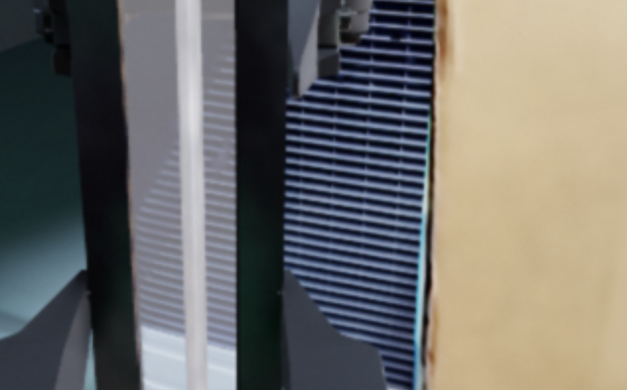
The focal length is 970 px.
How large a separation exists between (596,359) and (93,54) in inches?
16.33

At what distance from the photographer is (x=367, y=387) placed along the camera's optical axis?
0.13 m

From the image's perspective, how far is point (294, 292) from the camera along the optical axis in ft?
0.51

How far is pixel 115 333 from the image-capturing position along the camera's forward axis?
158 mm

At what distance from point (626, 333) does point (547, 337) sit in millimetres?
37

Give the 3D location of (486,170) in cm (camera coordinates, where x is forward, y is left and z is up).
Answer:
(46.5, -8.1, 1.2)

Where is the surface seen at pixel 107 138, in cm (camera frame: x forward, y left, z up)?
(14.3, 3.1, 0.8)

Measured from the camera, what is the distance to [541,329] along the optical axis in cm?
50.1

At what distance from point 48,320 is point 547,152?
34.9 cm

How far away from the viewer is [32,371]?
0.13m

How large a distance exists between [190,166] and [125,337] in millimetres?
33

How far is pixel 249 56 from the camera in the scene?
0.14m

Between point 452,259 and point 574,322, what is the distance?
0.07 m

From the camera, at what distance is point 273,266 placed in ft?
0.51

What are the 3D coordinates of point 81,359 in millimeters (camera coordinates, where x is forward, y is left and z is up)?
(149, 36, -26)

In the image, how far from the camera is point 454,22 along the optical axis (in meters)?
0.43

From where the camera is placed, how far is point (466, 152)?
462 mm
